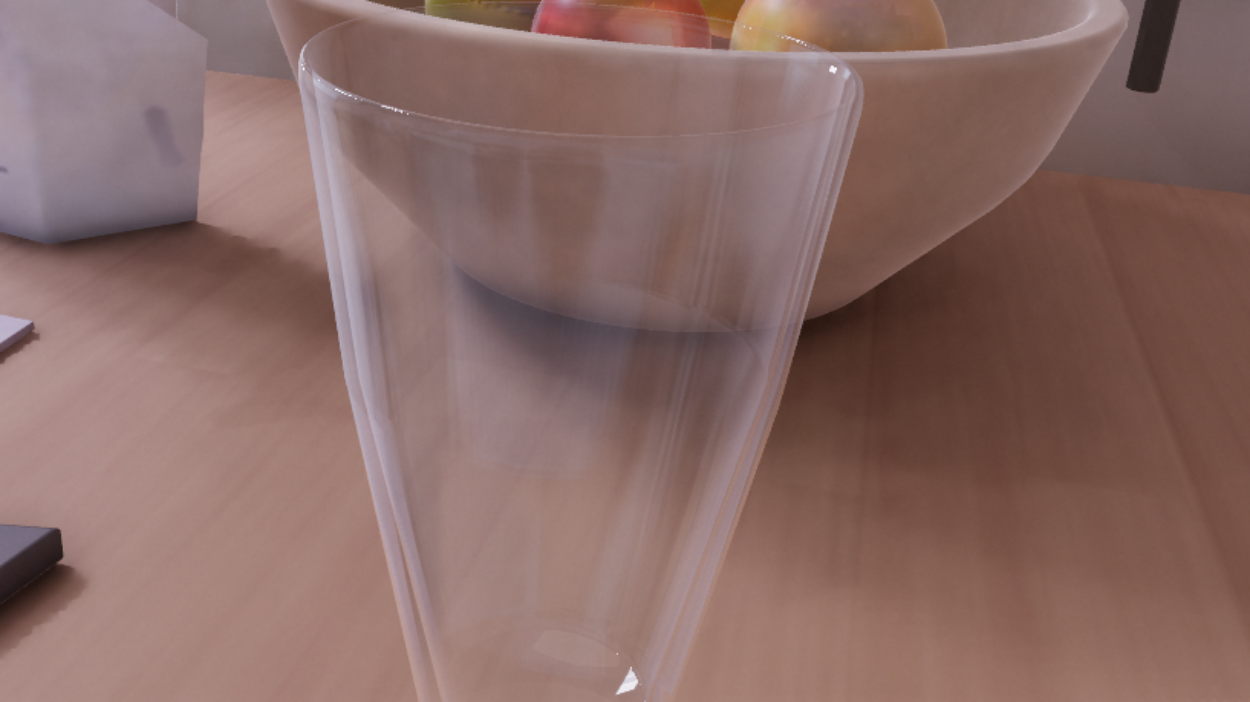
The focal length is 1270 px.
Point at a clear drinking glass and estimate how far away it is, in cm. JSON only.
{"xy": [631, 373], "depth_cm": 14.0}
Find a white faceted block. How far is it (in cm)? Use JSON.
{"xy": [13, 133], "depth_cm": 44.3}
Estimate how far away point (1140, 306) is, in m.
0.454
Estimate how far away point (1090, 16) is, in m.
0.392
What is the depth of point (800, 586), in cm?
29.3
